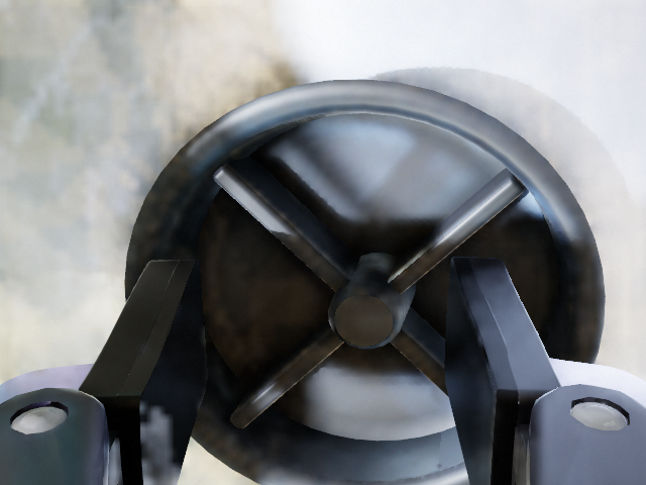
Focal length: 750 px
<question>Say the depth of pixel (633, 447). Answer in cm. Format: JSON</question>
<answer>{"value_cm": 6.4}</answer>
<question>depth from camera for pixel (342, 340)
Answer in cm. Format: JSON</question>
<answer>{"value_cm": 12.9}</answer>
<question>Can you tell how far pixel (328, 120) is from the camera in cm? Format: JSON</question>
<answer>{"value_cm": 12.9}</answer>
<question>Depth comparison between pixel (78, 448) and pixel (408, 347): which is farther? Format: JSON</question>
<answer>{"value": "pixel (408, 347)"}</answer>
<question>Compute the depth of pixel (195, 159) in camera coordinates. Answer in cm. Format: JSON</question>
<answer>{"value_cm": 11.7}</answer>
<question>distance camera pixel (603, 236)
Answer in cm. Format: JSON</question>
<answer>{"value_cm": 14.8}</answer>
